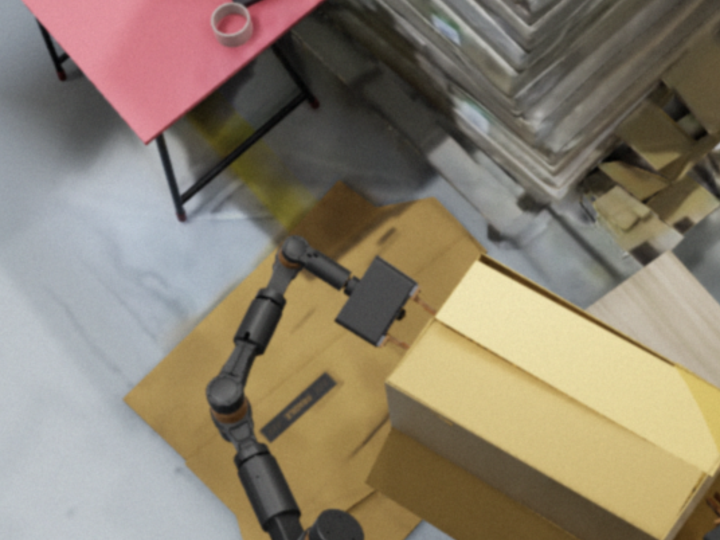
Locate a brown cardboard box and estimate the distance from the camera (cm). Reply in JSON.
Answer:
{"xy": [603, 495], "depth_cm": 248.1}

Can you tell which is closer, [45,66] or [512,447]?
[512,447]

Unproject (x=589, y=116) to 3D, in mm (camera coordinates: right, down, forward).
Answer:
(544, -366, 3601)

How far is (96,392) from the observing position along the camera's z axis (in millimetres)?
3820

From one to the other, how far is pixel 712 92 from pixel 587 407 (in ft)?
4.521

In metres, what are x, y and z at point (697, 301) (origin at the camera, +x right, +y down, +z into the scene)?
(0.663, 0.063, 2.971)

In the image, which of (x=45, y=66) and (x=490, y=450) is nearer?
(x=490, y=450)

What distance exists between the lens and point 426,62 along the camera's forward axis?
3.696m

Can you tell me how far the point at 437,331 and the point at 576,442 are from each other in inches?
12.22

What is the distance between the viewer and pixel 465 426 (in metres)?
2.547

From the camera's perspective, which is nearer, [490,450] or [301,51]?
[490,450]

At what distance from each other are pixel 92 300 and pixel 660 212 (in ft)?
4.847

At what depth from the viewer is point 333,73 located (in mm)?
4124

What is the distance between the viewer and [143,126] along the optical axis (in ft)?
10.627

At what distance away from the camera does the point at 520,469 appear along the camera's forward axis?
8.389 feet

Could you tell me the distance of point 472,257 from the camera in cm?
384.0

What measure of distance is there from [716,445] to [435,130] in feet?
5.207

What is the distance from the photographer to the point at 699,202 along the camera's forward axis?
373.5cm
